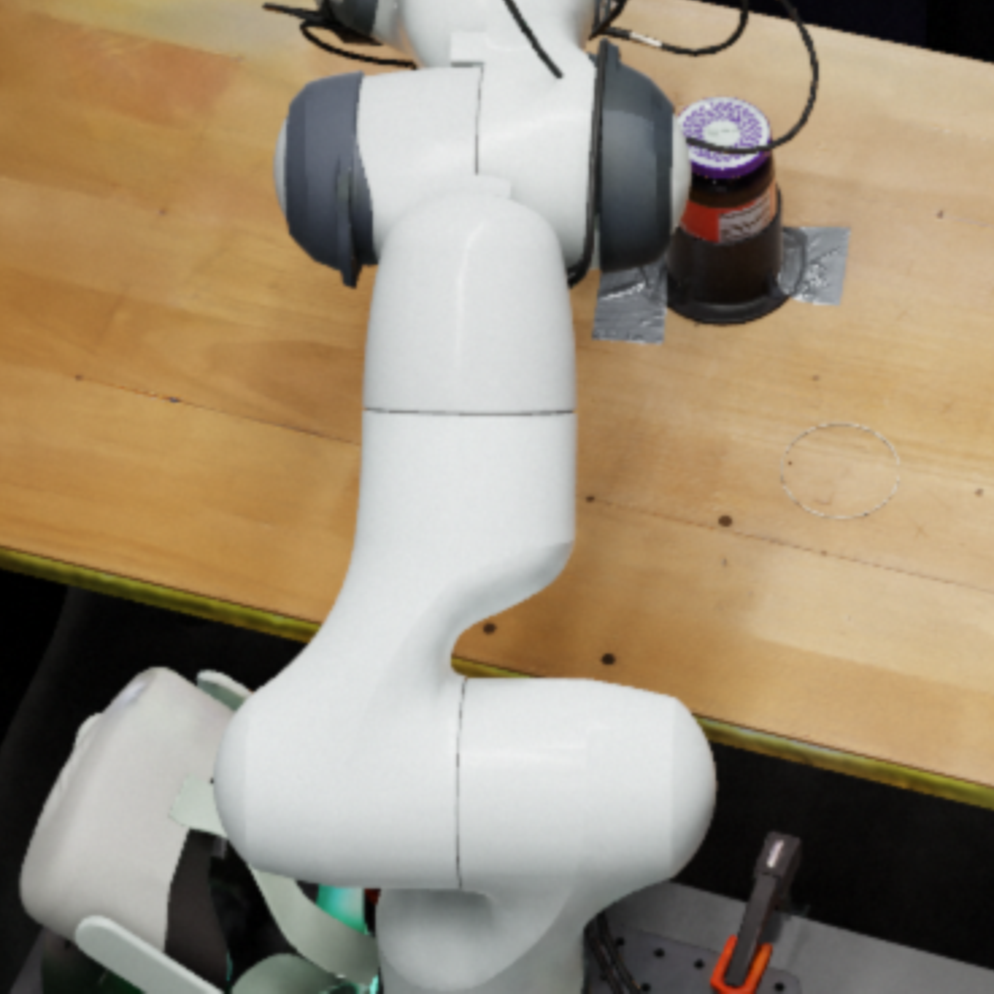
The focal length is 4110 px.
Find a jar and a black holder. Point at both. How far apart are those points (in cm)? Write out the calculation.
Jar: pixel (733, 203), depth ≈ 271.6 cm
Black holder: pixel (714, 284), depth ≈ 277.4 cm
Gap across the image ≈ 5.3 cm
Depth gap = 277.4 - 271.6 = 5.8 cm
Distance = sqrt(gap across the image^2 + depth gap^2) = sqrt(5.3^2 + 5.8^2) = 7.9 cm
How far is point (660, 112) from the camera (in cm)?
215.7
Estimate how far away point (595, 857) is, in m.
2.079
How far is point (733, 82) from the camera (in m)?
2.924
